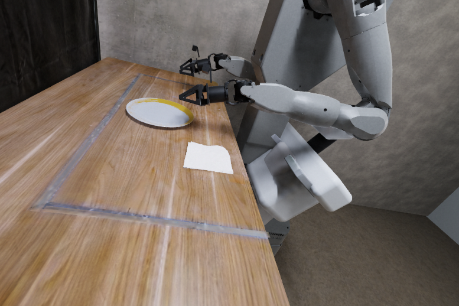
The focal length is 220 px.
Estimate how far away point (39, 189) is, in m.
0.448
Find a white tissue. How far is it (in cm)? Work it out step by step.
Location: (211, 162)
Edges: (186, 154), (230, 160)
Apparent size = √((230 - 186)² + (160 - 154)²) = 44 px
True size ≈ 14.3 cm
Distance from the camera = focal length × true size / apparent size = 220 × 14.3 / 44 = 71.5 cm
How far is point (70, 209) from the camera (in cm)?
42.7
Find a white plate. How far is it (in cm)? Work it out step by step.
Location: (163, 113)
Edges: (126, 105), (193, 119)
Apparent size = √((193 - 126)² + (119 - 105)²) = 68 px
True size ≈ 26.0 cm
Distance from the camera = focal length × true size / apparent size = 220 × 26.0 / 68 = 84.1 cm
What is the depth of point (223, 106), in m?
1.151
